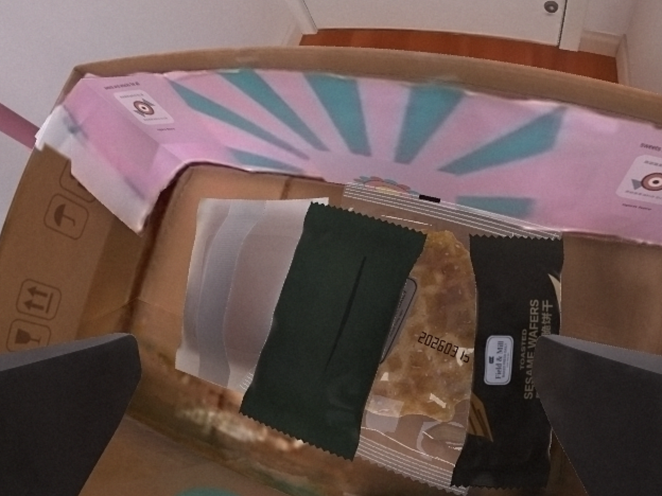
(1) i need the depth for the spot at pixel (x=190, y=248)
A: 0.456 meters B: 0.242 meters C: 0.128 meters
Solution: B
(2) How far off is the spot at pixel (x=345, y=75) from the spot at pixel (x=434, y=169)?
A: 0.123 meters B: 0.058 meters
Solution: B
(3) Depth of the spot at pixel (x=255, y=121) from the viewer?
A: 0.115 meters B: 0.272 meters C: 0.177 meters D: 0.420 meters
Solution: C
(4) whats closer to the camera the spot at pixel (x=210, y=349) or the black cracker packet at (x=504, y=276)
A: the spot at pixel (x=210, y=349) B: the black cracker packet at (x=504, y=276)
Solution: B
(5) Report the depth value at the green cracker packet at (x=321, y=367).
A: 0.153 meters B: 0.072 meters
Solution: A
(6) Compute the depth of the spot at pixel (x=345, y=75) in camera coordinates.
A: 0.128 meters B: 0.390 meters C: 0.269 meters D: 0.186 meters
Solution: A
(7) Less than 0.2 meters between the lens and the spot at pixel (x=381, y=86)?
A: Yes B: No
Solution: A
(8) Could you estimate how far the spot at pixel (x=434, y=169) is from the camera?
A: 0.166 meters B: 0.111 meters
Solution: A
